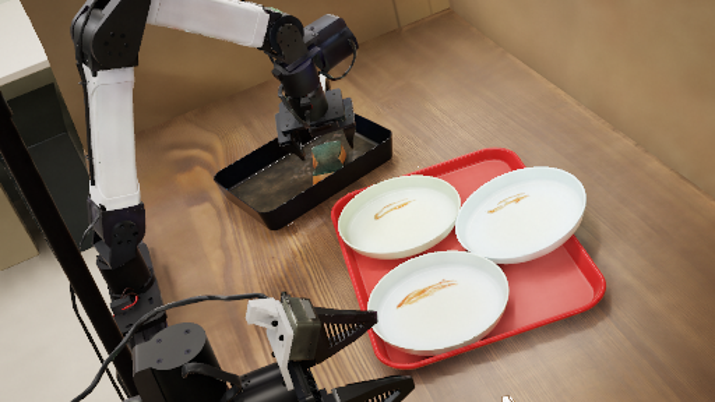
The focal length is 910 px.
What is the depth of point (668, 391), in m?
0.984
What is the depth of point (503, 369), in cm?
106.9
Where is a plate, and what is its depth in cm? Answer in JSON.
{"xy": [416, 225], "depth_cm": 132.8}
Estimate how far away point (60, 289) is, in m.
2.776
